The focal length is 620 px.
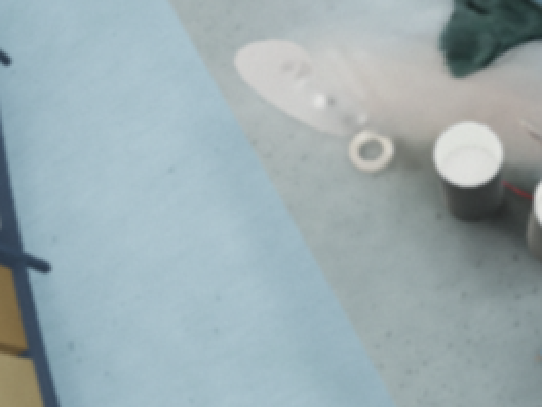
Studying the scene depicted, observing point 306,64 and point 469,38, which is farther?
point 306,64

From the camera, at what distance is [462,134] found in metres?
0.926

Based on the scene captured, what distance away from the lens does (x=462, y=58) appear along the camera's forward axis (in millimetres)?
1100

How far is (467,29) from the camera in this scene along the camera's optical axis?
111.0 cm

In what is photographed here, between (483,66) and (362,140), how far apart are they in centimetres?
27.0

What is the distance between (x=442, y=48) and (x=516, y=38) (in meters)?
0.144

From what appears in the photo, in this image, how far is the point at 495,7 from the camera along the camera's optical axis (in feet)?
3.598

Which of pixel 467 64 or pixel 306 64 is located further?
pixel 306 64

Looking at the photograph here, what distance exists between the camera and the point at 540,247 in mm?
883

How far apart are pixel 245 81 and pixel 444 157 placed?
47.8 centimetres

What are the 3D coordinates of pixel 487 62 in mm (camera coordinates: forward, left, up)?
(1082, -403, 259)

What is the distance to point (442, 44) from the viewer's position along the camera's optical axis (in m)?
1.127

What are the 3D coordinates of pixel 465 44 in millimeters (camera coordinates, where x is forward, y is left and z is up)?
(1101, -366, 298)

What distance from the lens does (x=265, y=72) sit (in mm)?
1242

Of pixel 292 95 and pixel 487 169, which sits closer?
pixel 487 169

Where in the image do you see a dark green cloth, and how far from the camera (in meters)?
[481,23], 1.092 meters

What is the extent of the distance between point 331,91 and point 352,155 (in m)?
0.150

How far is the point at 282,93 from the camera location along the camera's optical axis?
1212 millimetres
